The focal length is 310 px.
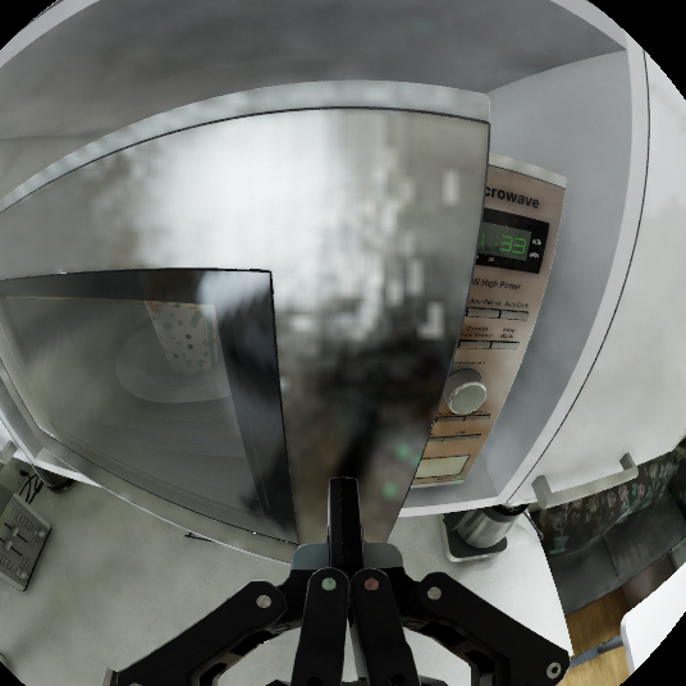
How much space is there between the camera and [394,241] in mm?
65

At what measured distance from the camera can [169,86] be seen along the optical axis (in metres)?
0.21

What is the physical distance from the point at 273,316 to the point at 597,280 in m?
0.20

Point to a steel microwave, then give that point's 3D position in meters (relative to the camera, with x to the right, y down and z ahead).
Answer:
[238, 255], at (-0.026, -0.023, 0.073)

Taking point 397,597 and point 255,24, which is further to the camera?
point 255,24

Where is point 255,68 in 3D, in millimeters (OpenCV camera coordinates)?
(-81, -278, 211)

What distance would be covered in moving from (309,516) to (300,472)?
3.8cm

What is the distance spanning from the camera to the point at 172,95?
23.9 cm

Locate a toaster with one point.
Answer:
(18, 516)

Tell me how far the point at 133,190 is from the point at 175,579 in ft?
2.73

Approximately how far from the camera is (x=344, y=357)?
83 millimetres

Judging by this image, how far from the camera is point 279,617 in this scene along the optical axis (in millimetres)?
58

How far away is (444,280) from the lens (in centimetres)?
6.8

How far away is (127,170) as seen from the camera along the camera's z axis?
0.209 ft

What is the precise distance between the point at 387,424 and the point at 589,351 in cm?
17.7

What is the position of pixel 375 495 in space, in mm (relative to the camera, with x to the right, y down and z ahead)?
(14, 62, 113)

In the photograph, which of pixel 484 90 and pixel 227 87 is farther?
pixel 227 87

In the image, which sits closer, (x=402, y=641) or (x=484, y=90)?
(x=402, y=641)

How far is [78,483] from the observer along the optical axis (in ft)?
2.18
